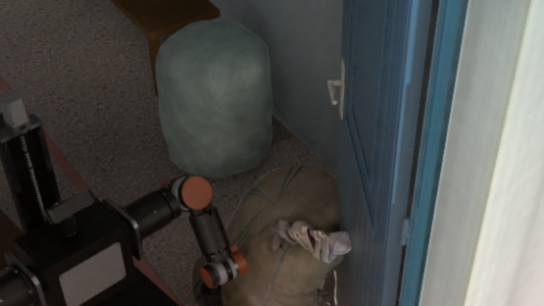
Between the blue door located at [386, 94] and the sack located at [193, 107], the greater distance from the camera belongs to the sack.
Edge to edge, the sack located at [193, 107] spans 0.5 m.
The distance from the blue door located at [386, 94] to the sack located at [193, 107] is 1.8 m.
